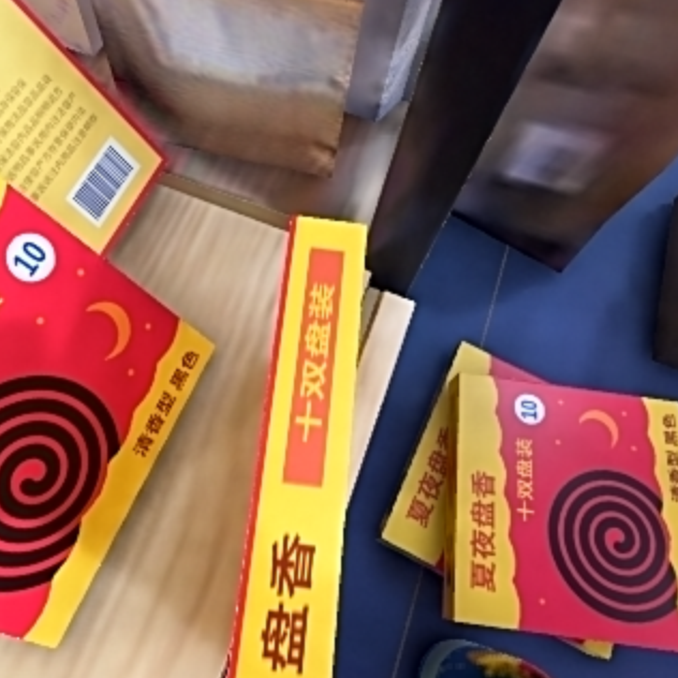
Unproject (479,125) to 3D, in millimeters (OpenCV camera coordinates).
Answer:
(46, -74, 210)

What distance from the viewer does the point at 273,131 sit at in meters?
0.318

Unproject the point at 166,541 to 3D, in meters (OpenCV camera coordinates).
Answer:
(-0.075, 0.082, 0.281)

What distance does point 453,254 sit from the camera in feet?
1.528

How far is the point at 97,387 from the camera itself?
0.251 m

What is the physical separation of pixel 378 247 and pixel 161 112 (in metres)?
0.134

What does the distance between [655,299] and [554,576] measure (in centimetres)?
22.3

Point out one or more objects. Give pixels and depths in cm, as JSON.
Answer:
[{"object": "red yellow coil box", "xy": [303, 365], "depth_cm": 17.3}, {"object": "small brown carton", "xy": [230, 20], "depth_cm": 25.2}]

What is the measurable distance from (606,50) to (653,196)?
0.724ft

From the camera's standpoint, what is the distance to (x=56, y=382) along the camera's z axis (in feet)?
0.781

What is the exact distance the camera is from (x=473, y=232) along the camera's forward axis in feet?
1.554

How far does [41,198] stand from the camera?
0.273 meters

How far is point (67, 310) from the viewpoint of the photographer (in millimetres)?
238

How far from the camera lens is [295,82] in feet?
0.922
